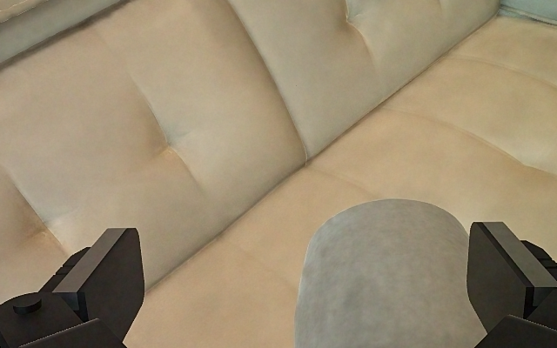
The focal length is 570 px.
1. Which is nearer to the camera, would you say: the point at x=227, y=343 or the point at x=222, y=114?
The point at x=227, y=343.
2. Say how far the point at x=513, y=248 is from the point at x=354, y=152.
About 32.9 in.
3. How far does the point at x=222, y=114 sit from the point at x=227, y=343?
About 12.9 in.
4. Distance of the point at x=513, y=248 from the lens?
About 4.9 in.
